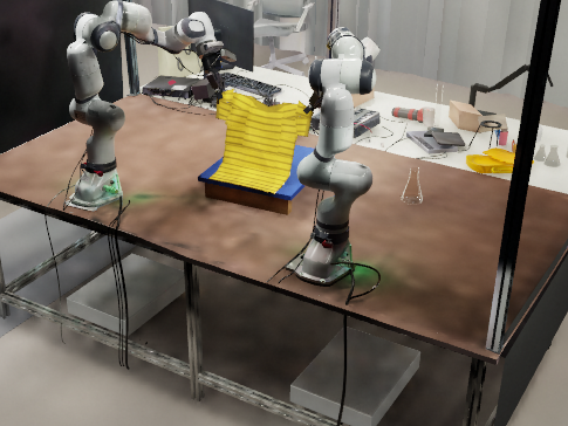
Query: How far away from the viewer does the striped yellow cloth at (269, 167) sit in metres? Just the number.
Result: 3.43
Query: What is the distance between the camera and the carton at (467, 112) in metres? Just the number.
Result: 4.10
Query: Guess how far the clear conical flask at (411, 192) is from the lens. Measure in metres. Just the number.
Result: 3.42
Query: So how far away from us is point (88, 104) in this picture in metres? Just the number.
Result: 3.31
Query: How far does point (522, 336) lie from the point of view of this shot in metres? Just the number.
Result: 2.74
